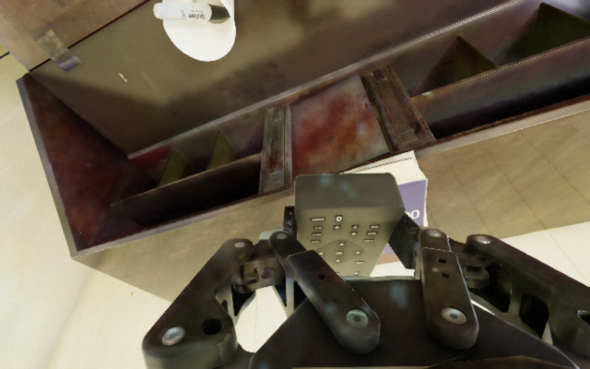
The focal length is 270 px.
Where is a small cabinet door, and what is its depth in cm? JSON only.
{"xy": [343, 139], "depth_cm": 40.7}
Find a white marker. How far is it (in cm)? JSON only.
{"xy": [180, 10], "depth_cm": 32.8}
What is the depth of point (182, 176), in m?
0.616
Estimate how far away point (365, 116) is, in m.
0.413
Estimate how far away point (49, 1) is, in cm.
41.3
